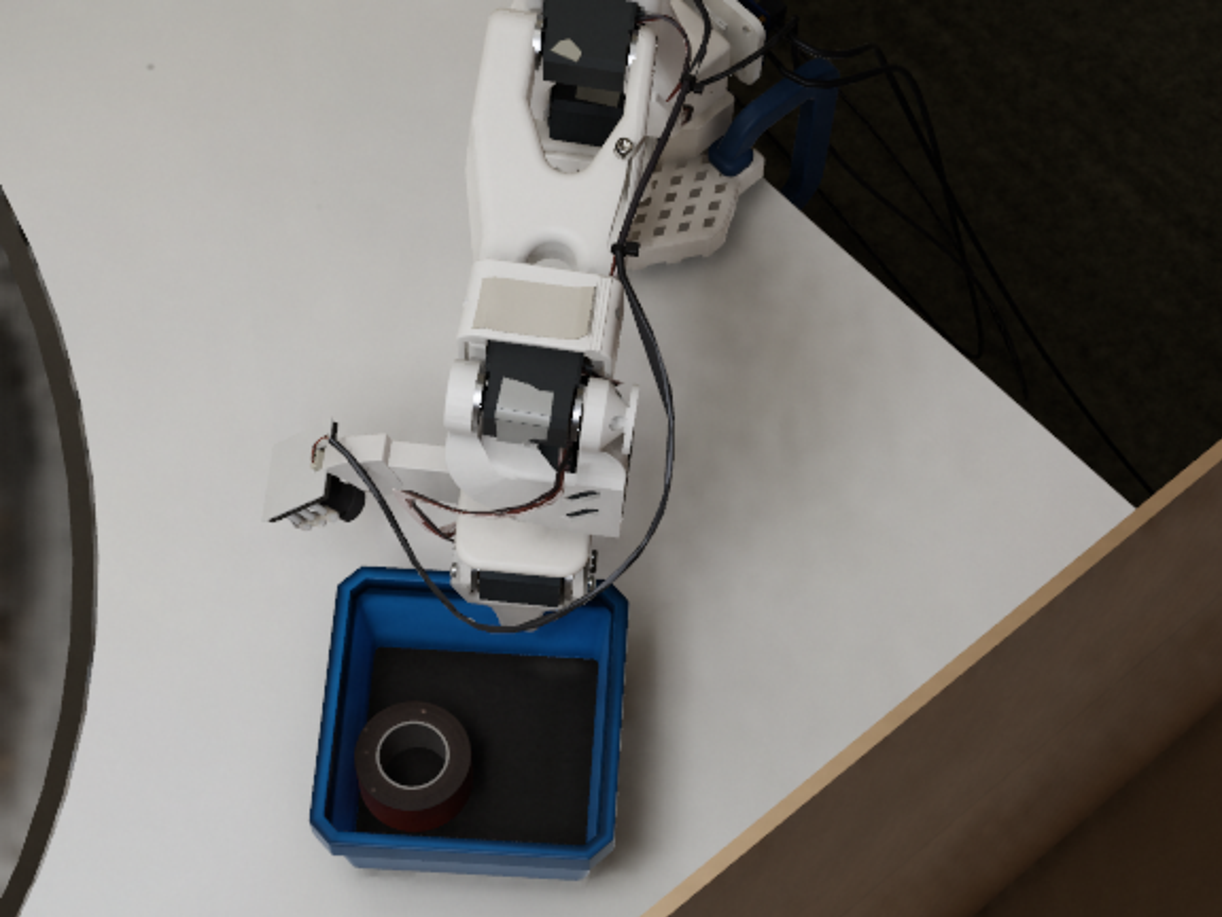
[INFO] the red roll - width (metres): 0.045
